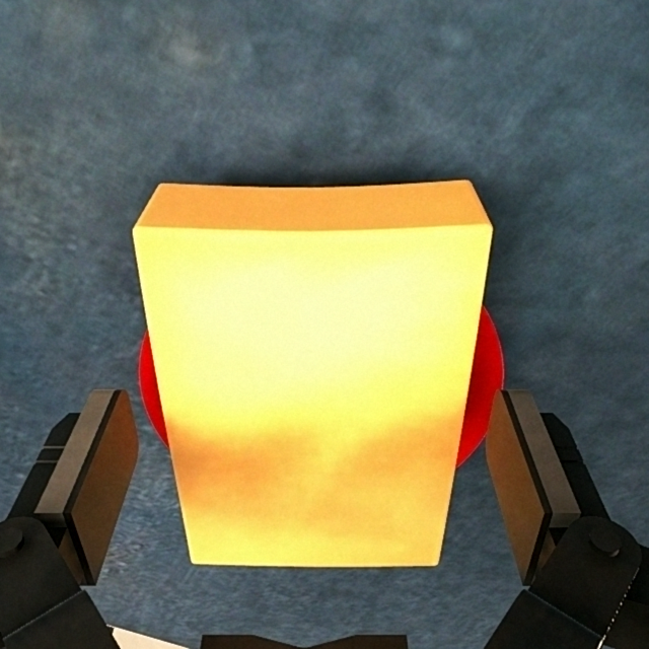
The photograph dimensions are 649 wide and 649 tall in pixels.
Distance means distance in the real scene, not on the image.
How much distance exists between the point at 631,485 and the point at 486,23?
0.16 meters

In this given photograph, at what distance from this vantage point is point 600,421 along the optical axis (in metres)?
0.20

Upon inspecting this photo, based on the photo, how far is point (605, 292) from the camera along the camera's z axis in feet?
0.57

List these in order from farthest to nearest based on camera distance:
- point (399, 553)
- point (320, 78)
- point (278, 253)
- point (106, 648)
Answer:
point (399, 553) > point (320, 78) > point (278, 253) > point (106, 648)

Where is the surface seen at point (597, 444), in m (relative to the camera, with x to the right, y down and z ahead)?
(0.089, 0.039, 0.205)

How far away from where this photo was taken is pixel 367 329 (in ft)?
0.42

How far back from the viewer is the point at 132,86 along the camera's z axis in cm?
14.3

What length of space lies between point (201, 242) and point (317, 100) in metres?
0.05

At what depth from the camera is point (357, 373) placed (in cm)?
13.6

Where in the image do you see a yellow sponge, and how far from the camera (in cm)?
(319,362), 13.4 cm

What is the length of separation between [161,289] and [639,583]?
10.0 cm

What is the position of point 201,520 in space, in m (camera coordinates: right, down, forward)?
(-0.032, 0.050, 0.163)

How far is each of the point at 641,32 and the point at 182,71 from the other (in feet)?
0.33

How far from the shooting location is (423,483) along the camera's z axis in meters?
0.15

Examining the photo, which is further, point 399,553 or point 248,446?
point 399,553

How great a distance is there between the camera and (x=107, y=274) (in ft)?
0.56

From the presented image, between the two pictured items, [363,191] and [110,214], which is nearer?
[363,191]

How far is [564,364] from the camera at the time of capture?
0.19 metres
